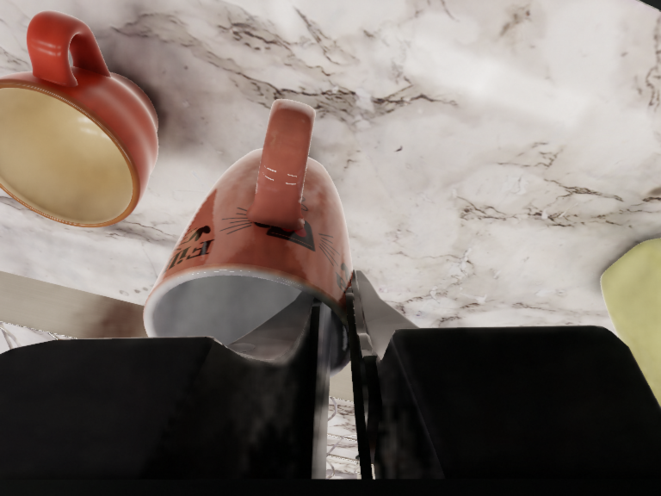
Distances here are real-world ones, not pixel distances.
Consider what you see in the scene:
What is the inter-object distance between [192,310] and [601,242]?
0.234 meters

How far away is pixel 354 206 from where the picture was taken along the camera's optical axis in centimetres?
22.4

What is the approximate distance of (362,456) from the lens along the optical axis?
85 millimetres

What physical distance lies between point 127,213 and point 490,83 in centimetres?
17.4

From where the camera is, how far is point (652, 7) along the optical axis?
15.1 centimetres

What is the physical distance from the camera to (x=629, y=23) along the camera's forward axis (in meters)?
0.155

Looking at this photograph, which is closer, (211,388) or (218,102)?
(211,388)

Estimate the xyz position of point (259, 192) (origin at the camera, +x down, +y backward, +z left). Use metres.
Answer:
(-0.015, -0.102, 0.019)

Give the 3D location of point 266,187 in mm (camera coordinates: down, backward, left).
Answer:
(-16, -99, 17)

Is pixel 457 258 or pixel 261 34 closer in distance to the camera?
pixel 261 34

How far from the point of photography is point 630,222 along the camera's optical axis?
219mm

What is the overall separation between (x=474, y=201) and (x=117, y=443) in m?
0.215

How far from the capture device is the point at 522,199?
214mm

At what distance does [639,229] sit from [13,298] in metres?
0.352

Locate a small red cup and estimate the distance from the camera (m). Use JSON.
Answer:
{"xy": [73, 164], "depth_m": 0.187}

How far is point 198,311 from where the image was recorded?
149mm

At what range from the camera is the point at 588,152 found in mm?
193

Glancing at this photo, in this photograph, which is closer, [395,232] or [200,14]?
[200,14]
